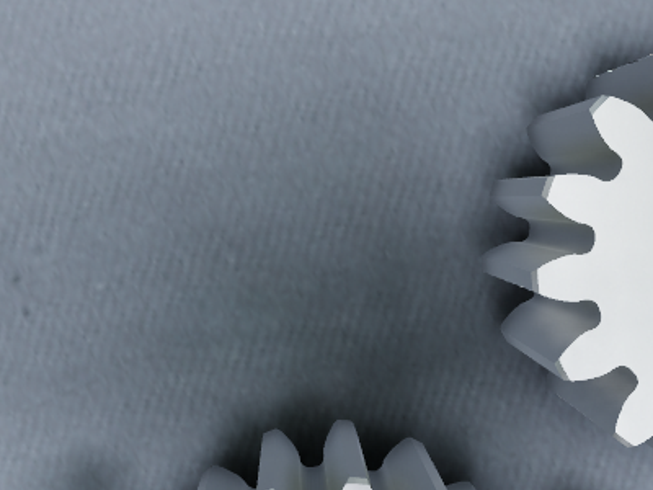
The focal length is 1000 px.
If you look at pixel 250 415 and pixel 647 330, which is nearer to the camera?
pixel 647 330

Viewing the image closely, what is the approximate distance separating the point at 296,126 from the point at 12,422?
48mm

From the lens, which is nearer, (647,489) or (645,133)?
(645,133)

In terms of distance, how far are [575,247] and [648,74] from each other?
18 mm

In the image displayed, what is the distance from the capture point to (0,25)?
4.51 inches

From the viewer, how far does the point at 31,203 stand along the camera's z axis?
116mm

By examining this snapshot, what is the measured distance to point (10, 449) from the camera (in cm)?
11.7

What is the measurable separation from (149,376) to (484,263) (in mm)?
41

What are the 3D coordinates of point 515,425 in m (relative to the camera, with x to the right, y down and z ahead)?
(0.022, 0.021, 0.119)

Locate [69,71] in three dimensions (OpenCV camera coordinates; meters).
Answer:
(-0.030, -0.020, 0.115)

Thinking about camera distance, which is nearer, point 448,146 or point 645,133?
point 645,133

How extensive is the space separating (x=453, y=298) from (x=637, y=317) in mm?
28

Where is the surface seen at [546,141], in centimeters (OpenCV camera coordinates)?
(2.4, -1.1, 11.1)

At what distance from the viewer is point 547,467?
119 mm

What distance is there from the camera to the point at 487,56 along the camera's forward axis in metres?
0.117

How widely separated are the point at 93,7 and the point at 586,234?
0.199 feet

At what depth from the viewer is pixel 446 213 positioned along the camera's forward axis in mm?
118

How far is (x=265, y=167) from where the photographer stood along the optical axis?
0.382 feet

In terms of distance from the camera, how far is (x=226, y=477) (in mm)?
115

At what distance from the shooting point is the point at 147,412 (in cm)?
11.7

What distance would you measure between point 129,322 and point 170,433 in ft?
0.046
